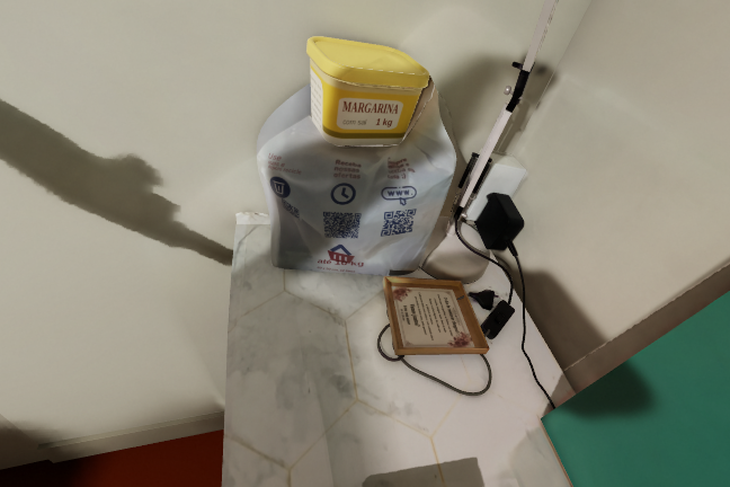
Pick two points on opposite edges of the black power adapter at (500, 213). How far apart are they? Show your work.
Physical span ≈ 10.1 cm
Edge pixels: (493, 250), (505, 193)
Apparent span = sqrt((505 - 493)^2 + (250 - 193)^2) = 58 px
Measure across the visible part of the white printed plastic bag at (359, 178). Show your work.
Physical span ≈ 23.2 cm
Edge pixels: (262, 184), (453, 173)
Apparent span = sqrt((453 - 262)^2 + (184 - 173)^2) = 191 px
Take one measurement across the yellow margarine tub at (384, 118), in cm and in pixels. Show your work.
Physical span ≈ 12.0 cm
Edge pixels: (311, 98), (408, 124)
Apparent span = sqrt((408 - 311)^2 + (124 - 98)^2) = 100 px
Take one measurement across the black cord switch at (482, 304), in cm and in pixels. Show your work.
Physical span ≈ 7.3 cm
Edge pixels: (469, 291), (503, 325)
Apparent span = sqrt((503 - 469)^2 + (325 - 291)^2) = 48 px
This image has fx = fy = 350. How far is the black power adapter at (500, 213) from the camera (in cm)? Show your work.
Distance from the camera = focal length * physical span / apparent span = 350 * 10.1 / 58 = 60.9 cm
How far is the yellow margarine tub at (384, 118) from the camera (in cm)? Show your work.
Distance from the camera = focal length * physical span / apparent span = 350 * 12.0 / 100 = 42.0 cm
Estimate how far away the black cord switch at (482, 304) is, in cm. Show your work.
Distance from the camera = focal length * physical span / apparent span = 350 * 7.3 / 48 = 53.2 cm
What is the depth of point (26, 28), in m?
0.34
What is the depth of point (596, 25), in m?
0.47
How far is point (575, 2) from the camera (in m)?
0.47
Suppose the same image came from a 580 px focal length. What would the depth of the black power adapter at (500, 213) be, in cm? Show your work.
Distance from the camera = focal length * physical span / apparent span = 580 * 10.1 / 58 = 101.0 cm
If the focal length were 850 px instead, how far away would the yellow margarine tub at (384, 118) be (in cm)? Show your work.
Distance from the camera = focal length * physical span / apparent span = 850 * 12.0 / 100 = 102.0 cm
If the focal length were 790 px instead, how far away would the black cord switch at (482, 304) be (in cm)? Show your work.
Distance from the camera = focal length * physical span / apparent span = 790 * 7.3 / 48 = 120.1 cm
